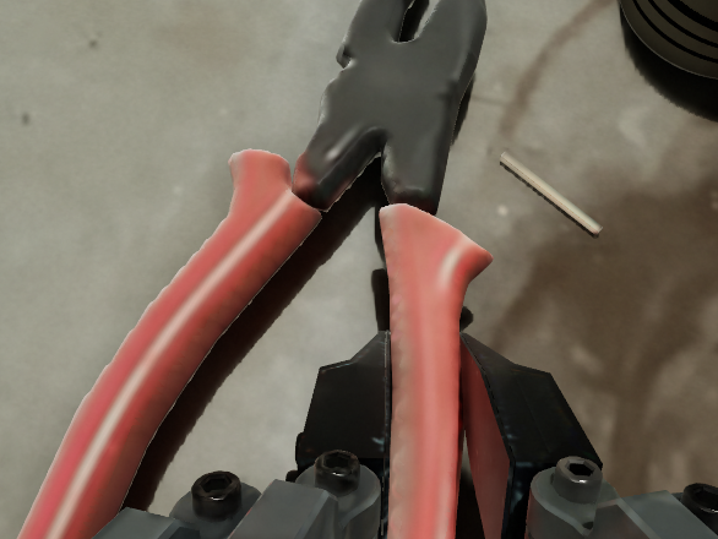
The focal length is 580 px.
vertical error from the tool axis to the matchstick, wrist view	Up: 2.9 cm
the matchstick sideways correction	Right: 3.5 cm
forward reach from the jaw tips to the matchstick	3.8 cm
